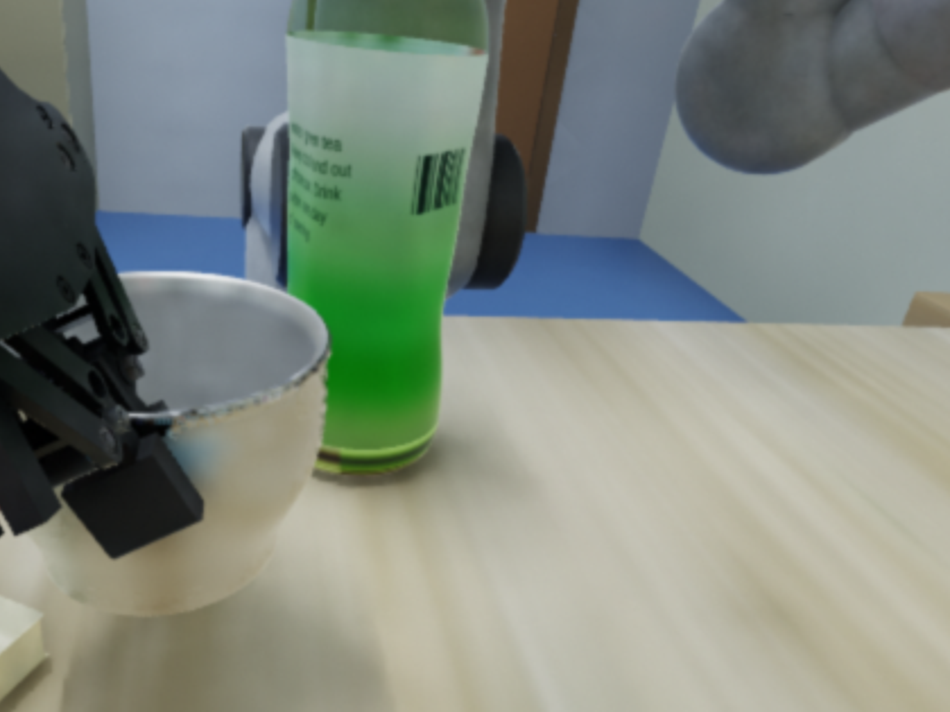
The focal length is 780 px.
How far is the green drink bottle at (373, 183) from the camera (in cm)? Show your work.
Actual span ≈ 6.0 cm
Endpoints: (287, 183), (463, 183)
Span in the image = 463 − 287 = 176 px
Depth = focal length × actual span ÷ span in the image = 780 × 6.0 ÷ 176 = 26.6 cm
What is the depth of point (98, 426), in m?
0.120
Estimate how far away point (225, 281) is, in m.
0.208
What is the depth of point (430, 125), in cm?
23.6
